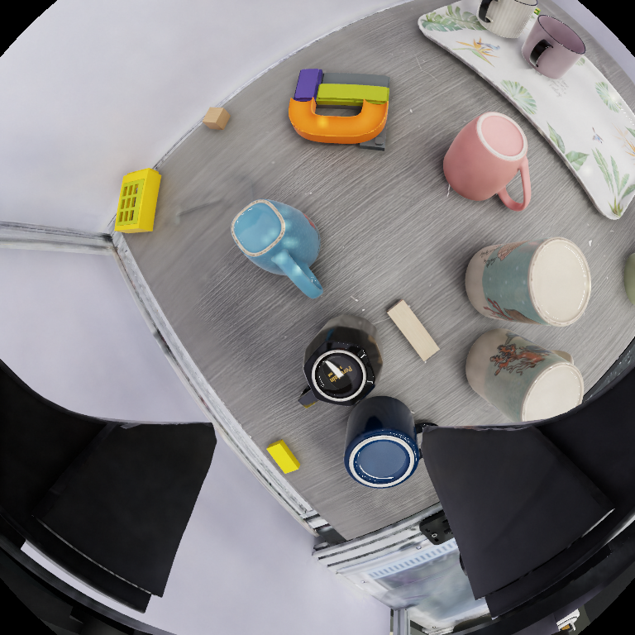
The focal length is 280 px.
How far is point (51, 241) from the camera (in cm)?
30.8
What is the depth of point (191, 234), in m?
0.373
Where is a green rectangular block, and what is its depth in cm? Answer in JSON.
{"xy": [350, 93], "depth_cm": 28.6}
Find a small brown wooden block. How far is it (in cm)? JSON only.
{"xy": [221, 117], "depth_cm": 32.7}
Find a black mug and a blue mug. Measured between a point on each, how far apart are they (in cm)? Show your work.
Black mug: at (349, 369), depth ≈ 24.0 cm
Blue mug: at (289, 253), depth ≈ 27.0 cm
Difference in the image plane ≈ 12.0 cm
Depth difference = 27.0 − 24.0 = 3.0 cm
Straight-line distance = √(difference in the image plane² + depth difference²) = √(12.0² + 3.0²) = 12.4 cm
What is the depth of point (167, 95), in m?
0.285
